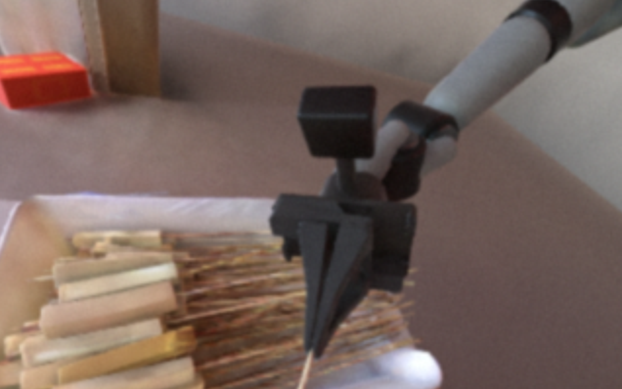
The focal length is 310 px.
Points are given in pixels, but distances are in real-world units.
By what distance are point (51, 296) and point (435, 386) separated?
0.358 metres

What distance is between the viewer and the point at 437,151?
0.299 m

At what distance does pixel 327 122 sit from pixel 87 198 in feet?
0.973

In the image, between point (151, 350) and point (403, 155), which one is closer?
point (151, 350)

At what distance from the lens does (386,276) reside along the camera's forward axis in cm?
22.1

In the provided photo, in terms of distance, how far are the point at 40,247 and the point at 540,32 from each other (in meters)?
0.531

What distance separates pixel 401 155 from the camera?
27.4 centimetres

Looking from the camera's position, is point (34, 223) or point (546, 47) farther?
point (546, 47)

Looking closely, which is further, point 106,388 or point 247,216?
point 247,216

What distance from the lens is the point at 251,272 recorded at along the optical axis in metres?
0.337

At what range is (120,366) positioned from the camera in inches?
7.95

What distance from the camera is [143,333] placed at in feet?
0.727

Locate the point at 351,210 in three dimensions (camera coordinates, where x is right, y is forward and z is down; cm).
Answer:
(2.8, 22.0, 1.4)

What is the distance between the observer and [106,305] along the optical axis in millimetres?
219

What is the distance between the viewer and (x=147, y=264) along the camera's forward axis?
264mm

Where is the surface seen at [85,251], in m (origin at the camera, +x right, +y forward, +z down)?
(-0.236, 0.313, 0.063)

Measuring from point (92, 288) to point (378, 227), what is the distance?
0.223 metres
